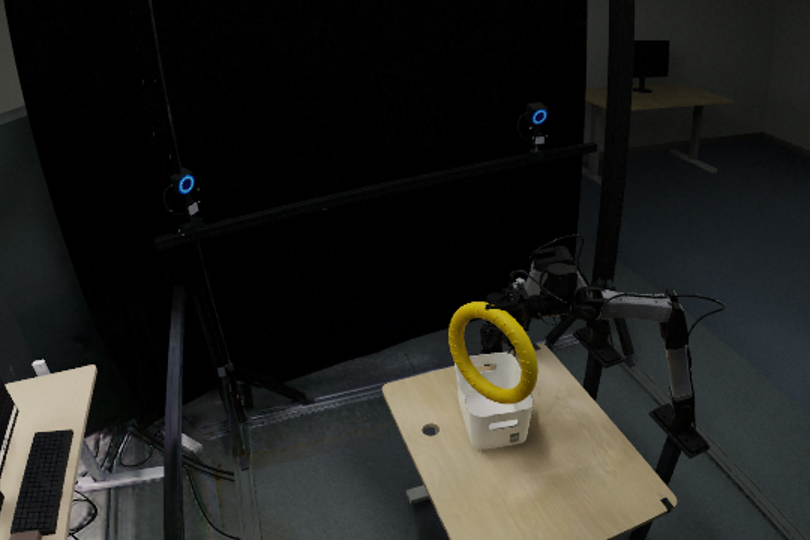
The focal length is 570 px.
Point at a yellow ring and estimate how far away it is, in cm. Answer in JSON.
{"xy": [467, 371], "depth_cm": 147.5}
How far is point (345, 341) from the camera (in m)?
2.848
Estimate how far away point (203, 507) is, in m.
2.111
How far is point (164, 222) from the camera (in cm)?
231.9
